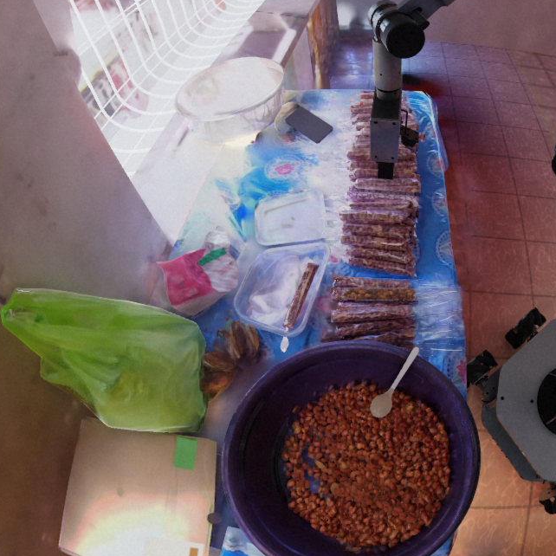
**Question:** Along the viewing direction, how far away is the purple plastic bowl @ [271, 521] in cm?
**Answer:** About 45.9 cm.

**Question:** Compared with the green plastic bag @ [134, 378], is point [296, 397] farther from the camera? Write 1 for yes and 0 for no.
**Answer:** 1

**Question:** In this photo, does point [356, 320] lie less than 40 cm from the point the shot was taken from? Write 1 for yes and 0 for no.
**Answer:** 0

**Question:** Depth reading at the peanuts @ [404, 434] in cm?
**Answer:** About 52.5 cm.

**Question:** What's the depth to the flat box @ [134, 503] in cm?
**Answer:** About 48.3 cm.

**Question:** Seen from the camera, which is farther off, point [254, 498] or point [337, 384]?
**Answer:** Point [337, 384].

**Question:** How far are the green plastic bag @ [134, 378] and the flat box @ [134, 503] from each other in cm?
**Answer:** About 21.5 cm.

